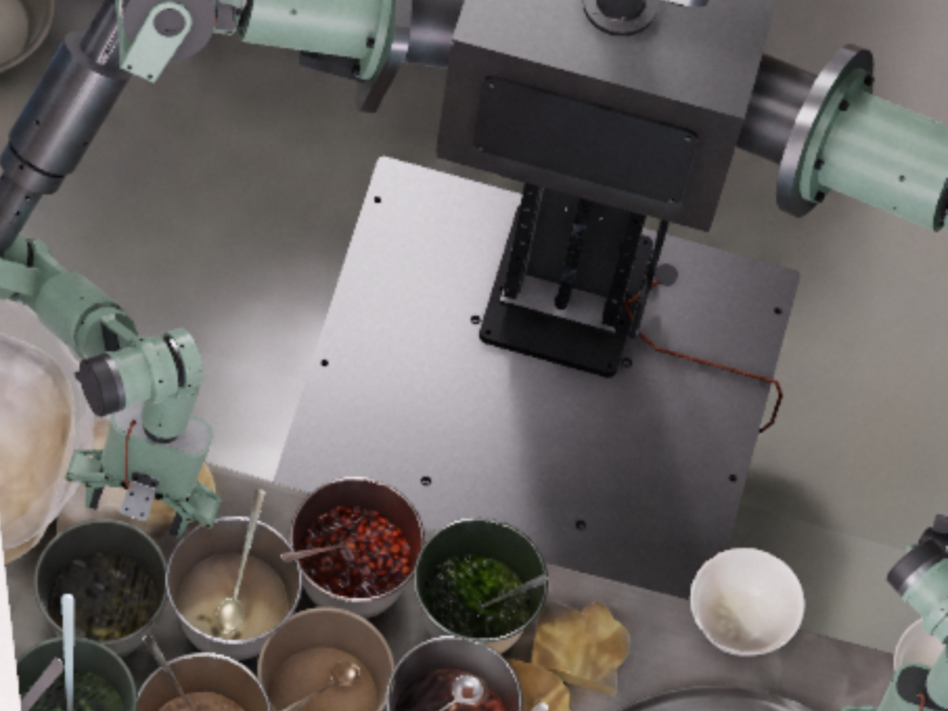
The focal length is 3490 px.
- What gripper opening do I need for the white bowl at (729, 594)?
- 11 cm
